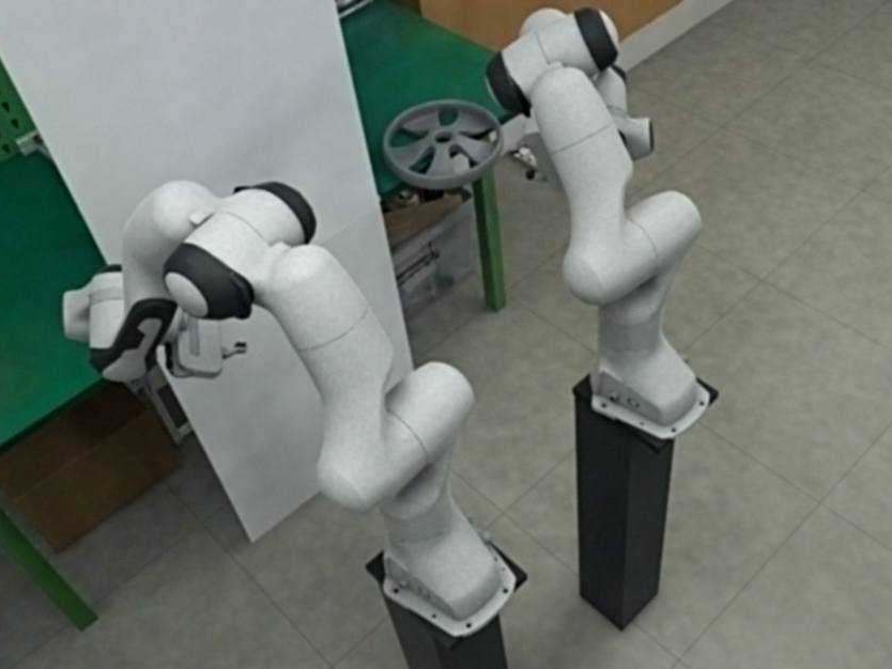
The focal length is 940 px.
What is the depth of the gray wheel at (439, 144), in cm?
225.8
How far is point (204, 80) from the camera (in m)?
1.723
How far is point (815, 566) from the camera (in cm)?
239.7
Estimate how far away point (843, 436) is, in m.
2.652
